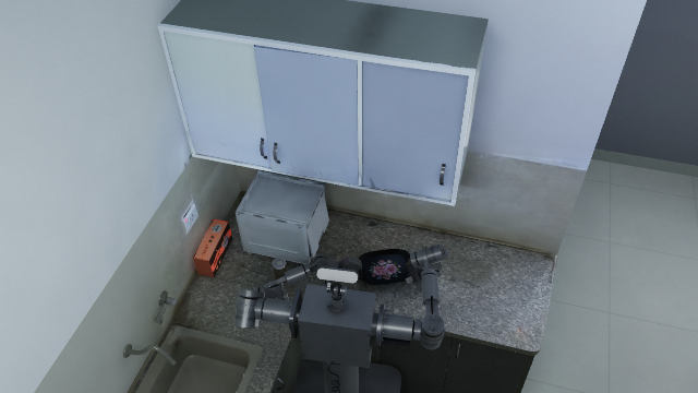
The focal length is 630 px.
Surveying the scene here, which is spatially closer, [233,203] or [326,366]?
[326,366]

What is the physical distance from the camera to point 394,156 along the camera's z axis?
2579 mm

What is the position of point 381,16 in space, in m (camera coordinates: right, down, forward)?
(0.125, -0.695, 2.448)

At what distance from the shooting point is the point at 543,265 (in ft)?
10.492

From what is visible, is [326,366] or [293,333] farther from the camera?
[326,366]

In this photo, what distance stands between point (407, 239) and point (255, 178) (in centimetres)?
85.3

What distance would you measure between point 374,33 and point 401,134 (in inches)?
15.86

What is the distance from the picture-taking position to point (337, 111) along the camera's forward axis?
97.81 inches

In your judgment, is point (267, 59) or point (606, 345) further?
point (606, 345)

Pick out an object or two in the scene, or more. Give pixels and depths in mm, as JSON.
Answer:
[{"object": "wall cupboard door", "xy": [413, 162], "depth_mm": 2573}, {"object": "orange box", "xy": [213, 259], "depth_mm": 3131}]

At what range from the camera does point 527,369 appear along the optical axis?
3070 millimetres

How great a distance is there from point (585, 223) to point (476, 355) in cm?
190.6

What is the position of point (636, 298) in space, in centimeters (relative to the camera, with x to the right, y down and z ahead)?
(185.8, 65.9, 408.5)

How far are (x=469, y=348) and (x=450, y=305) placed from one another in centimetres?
23.0

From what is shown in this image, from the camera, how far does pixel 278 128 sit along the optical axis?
2.626 meters

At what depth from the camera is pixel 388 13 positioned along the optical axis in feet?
8.084

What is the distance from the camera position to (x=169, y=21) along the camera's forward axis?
245.4cm

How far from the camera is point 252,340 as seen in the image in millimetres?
2932
